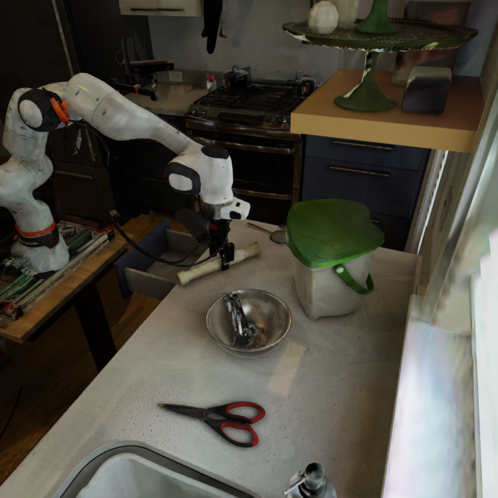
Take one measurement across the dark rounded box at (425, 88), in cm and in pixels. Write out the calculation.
Actual span ≈ 6.9 cm
Edges: (404, 87), (448, 91)
Span in pixels = √((448 - 404)² + (91 - 87)²) = 44 px
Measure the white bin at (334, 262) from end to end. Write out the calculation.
Actual span ≈ 30.4 cm
Edges: (329, 198), (345, 315)
Span in pixels = √((345 - 329)² + (315 - 198)²) = 118 px
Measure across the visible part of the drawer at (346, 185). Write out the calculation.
Actual span ≈ 63.9 cm
Edges: (303, 179), (411, 194)
Span in pixels = √((411 - 303)² + (194 - 179)²) = 109 px
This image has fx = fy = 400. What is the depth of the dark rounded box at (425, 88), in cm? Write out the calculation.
Distance from the camera = focal length · actual span / span in pixels = 400 · 6.9 / 44 = 62.7 cm
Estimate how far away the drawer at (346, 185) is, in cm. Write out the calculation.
Distance from the camera = focal length · actual span / span in pixels = 400 · 63.9 / 109 = 234.5 cm
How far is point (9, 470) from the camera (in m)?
1.618
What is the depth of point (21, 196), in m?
1.216
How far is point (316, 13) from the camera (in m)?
0.637
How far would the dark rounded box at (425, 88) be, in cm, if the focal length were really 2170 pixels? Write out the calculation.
Distance from the camera = focal length · actual span / span in pixels = 2170 · 6.9 / 44 = 340.3 cm
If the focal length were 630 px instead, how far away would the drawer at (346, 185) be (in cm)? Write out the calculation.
Distance from the camera = focal length · actual span / span in pixels = 630 · 63.9 / 109 = 369.3 cm
